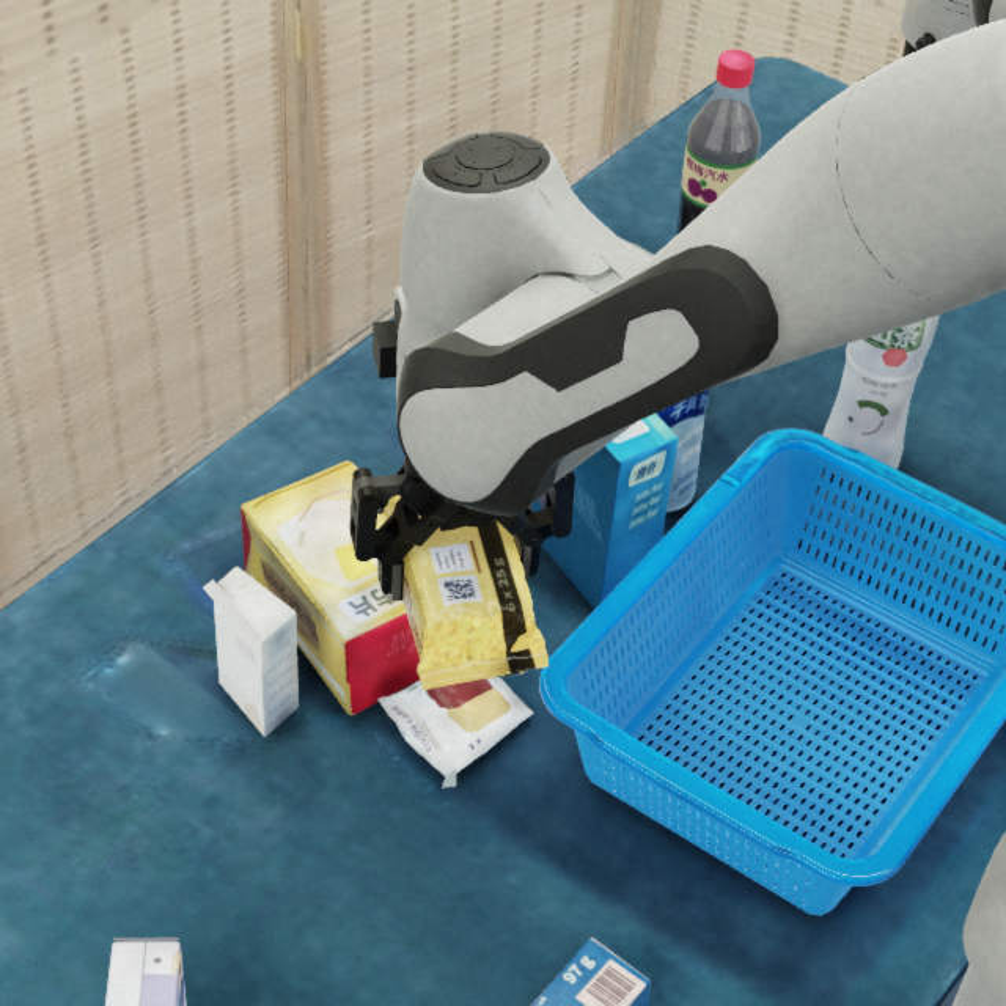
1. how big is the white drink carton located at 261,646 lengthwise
0.12 meters.
